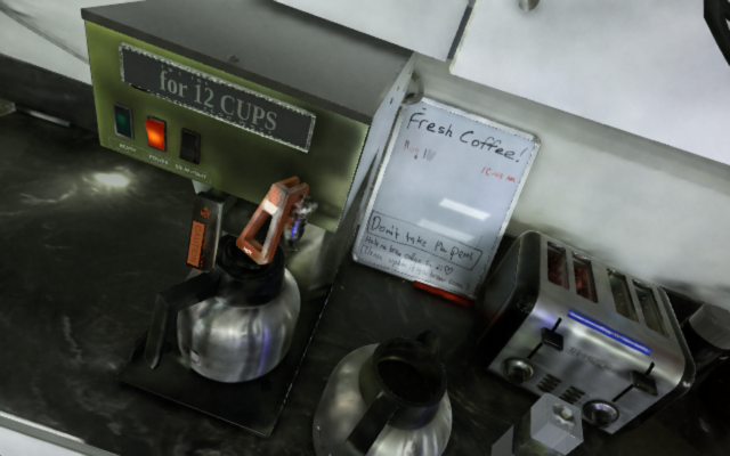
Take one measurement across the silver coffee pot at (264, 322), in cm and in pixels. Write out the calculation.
True size ≈ 17.8 cm
Edges: (157, 293), (297, 319)
Apparent size = sqrt((297 - 157)^2 + (319 - 293)^2) = 142 px
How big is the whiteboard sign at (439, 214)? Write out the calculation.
True size ≈ 35.0 cm
Edges: (416, 280), (475, 114)
Apparent size = sqrt((475 - 416)^2 + (280 - 114)^2) = 176 px
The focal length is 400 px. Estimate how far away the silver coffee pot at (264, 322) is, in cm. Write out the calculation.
Depth = focal length * true size / apparent size = 400 * 17.8 / 142 = 50.1 cm
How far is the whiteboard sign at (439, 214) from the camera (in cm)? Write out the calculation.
Depth = focal length * true size / apparent size = 400 * 35.0 / 176 = 79.5 cm
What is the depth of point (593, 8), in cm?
35.8
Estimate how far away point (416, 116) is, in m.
0.772
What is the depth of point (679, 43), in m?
0.369
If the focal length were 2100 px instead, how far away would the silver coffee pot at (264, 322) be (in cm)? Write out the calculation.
Depth = focal length * true size / apparent size = 2100 * 17.8 / 142 = 263.2 cm
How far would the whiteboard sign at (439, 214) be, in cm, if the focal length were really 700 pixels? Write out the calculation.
Depth = focal length * true size / apparent size = 700 * 35.0 / 176 = 139.2 cm
